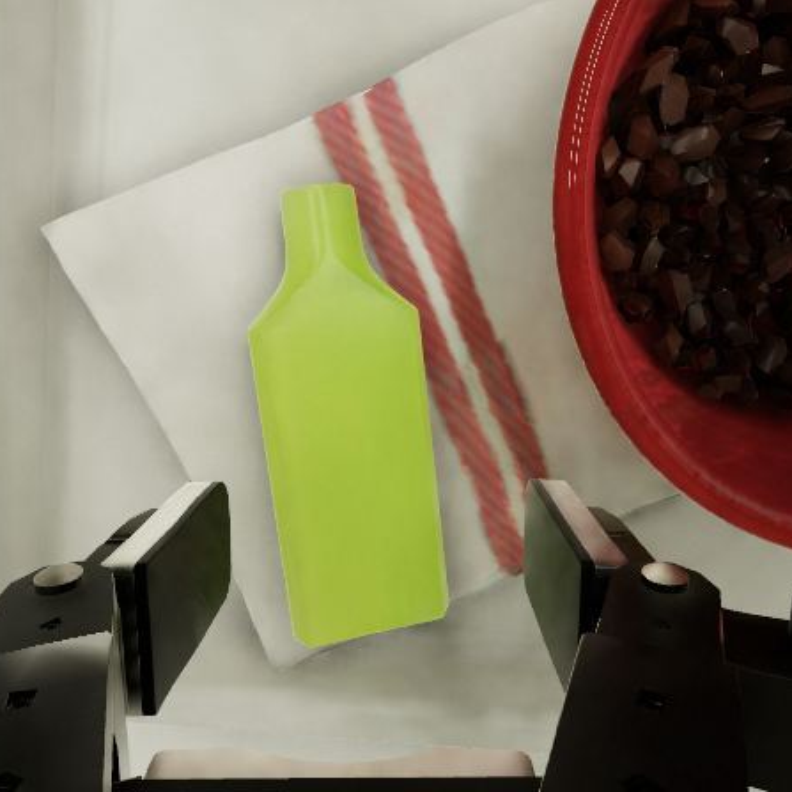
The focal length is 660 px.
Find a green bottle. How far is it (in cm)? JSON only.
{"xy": [390, 564], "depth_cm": 16.9}
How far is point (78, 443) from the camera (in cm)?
19.2
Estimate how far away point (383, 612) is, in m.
0.171
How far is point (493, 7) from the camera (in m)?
0.172
